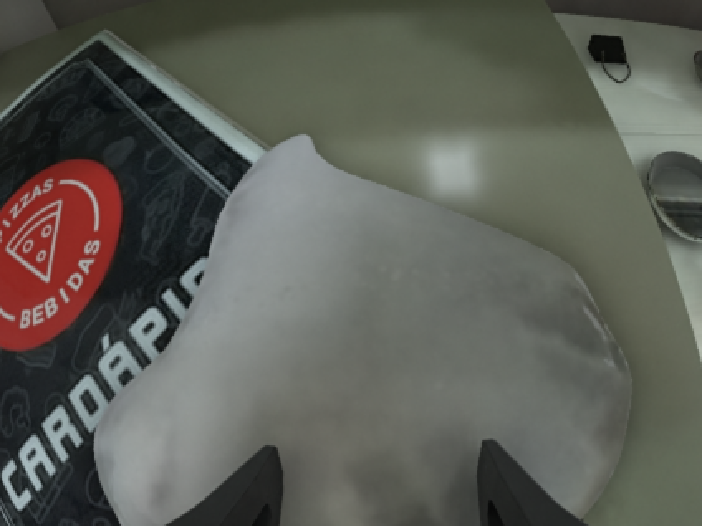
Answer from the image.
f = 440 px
**Question:** Find the depth of pixel (673, 460). Answer in cm.
**Answer:** ~11 centimeters.

**Question:** Distance between pixel (673, 460) and the small black block near (600, 43) please
Answer in cm.
**Answer:** ~40 centimeters.

**Question:** Which is the far one, pixel (610, 234) or the small black block near (600, 43)?
**Answer:** The small black block near (600, 43).

**Question:** Which one is more distant from the lens: pixel (590, 159) or pixel (76, 113)?
**Answer:** Pixel (76, 113).

**Question:** I'm checking: pixel (252, 196) further than 30 centimeters from the camera?
**Answer:** No.

**Question:** For this image, is the camera closer to pixel (490, 301) or not, when compared with pixel (504, 182)?
**Answer:** Yes.

